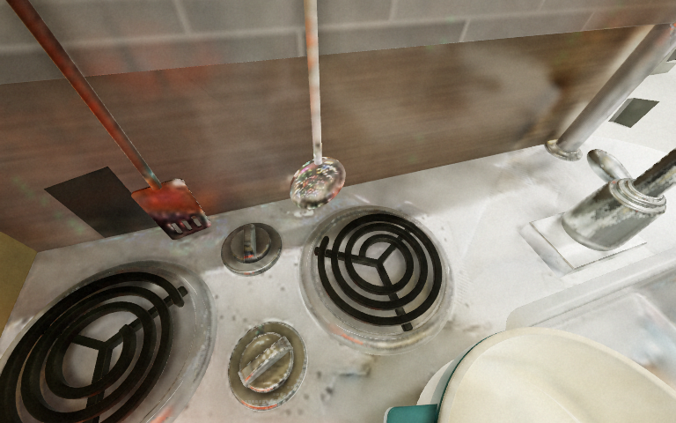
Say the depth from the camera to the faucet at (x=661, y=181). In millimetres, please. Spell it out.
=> one hundred eighty millimetres
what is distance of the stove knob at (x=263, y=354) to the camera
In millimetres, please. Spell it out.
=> one hundred sixty-four millimetres
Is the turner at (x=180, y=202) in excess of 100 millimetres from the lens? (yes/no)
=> yes
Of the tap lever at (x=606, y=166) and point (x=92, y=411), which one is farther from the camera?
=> the tap lever at (x=606, y=166)
